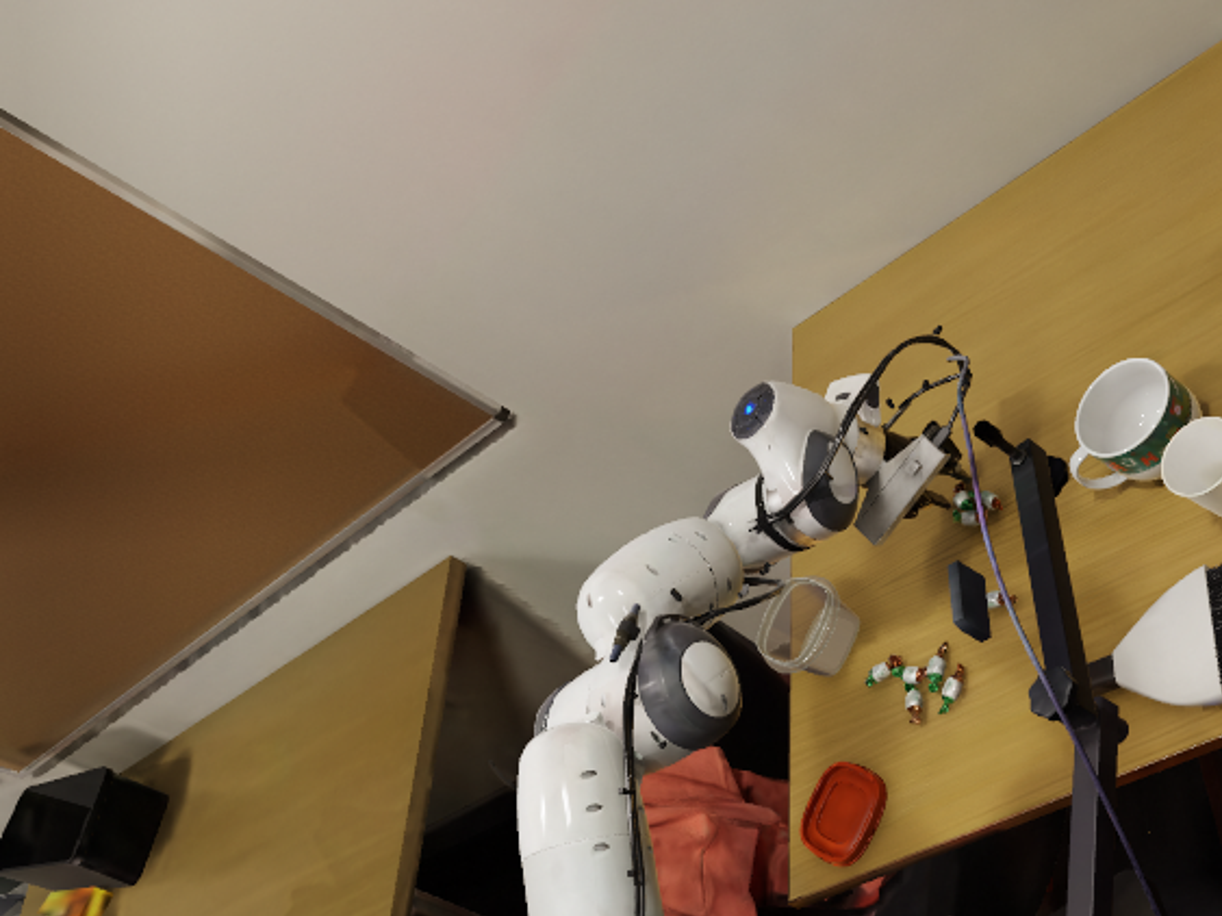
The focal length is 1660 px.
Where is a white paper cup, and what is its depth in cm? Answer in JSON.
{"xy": [1201, 461], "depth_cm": 168.9}
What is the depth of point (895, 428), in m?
2.203
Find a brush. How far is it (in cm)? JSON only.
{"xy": [1199, 647], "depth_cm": 162.7}
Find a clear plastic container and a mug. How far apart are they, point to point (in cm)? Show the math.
Clear plastic container: pixel (797, 615), depth ≈ 211.2 cm
Mug: pixel (1155, 402), depth ≈ 184.2 cm
Difference in the image plane ≈ 46.9 cm
Depth difference = 211.2 − 184.2 = 27.0 cm
Total distance = √(difference in the image plane² + depth difference²) = √(46.9² + 27.0²) = 54.1 cm
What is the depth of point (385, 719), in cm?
288.4
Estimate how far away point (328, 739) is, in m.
3.012
